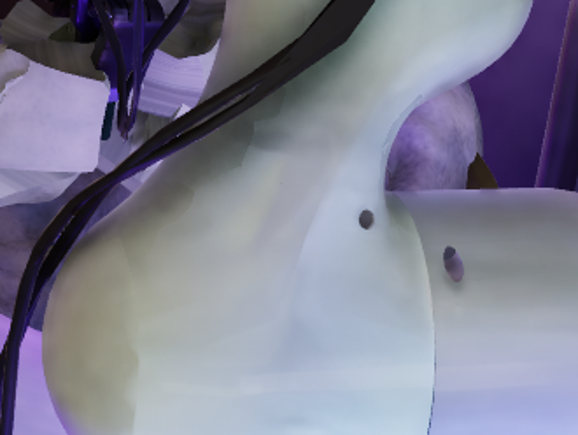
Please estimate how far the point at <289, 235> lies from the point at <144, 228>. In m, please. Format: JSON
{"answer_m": 0.05}
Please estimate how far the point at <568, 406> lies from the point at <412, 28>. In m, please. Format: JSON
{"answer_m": 0.15}
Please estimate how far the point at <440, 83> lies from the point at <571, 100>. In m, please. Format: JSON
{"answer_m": 1.54}
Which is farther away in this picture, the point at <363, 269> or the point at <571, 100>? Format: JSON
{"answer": "point at <571, 100>"}
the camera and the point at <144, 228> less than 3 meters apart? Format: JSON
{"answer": true}
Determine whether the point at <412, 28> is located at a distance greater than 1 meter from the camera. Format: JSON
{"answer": true}
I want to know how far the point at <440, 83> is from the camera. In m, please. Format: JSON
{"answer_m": 1.82}
